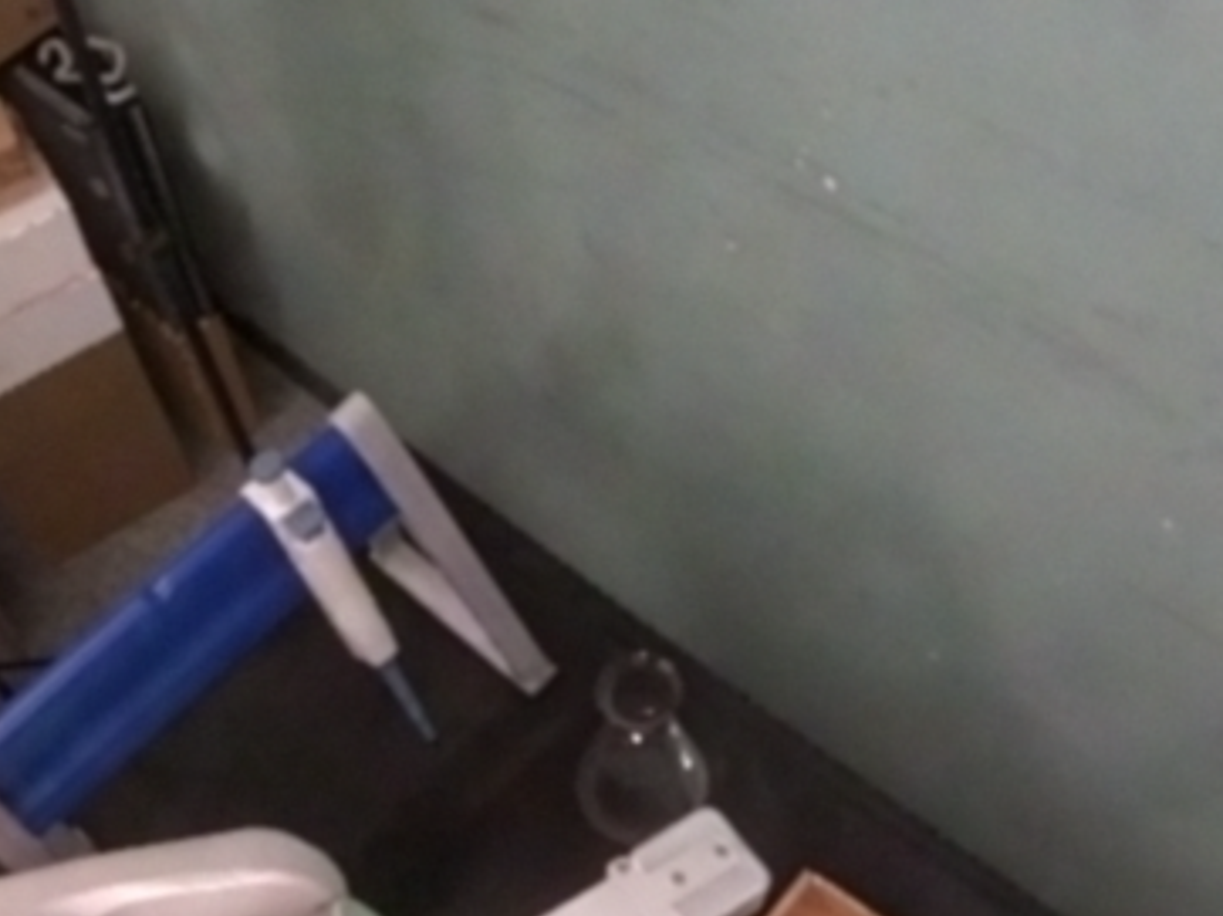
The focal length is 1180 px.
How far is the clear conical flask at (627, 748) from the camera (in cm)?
71.6
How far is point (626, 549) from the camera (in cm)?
146.7
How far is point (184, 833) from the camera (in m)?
0.720
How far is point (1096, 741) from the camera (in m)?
1.012
